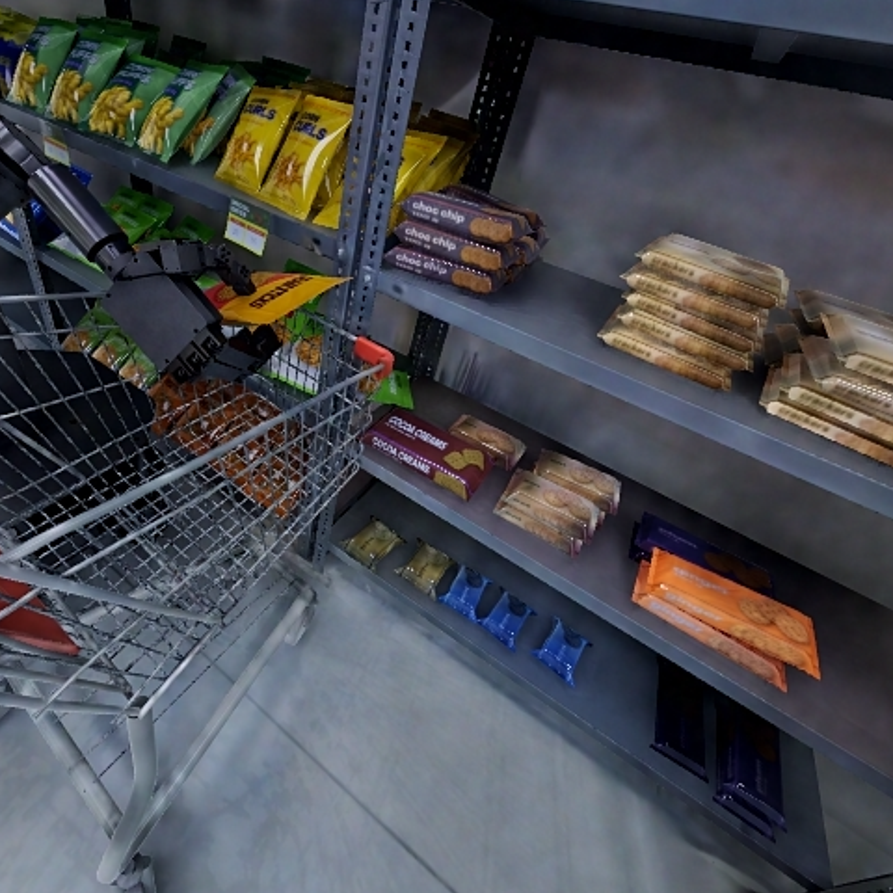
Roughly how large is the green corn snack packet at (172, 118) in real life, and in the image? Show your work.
Actual span ~ 22.8 cm
Opposite edges: (150, 155), (206, 63)
Span in the image = sqrt((206 - 150)**2 + (155 - 63)**2) = 108 px
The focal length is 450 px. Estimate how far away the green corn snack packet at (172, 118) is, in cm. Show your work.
Depth = focal length * actual span / span in the image = 450 * 22.8 / 108 = 95.0 cm
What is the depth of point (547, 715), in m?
1.054
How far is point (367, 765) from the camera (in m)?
0.917
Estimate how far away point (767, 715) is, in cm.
67.6
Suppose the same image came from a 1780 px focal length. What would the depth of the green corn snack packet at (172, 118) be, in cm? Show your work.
Depth = focal length * actual span / span in the image = 1780 * 22.8 / 108 = 375.8 cm
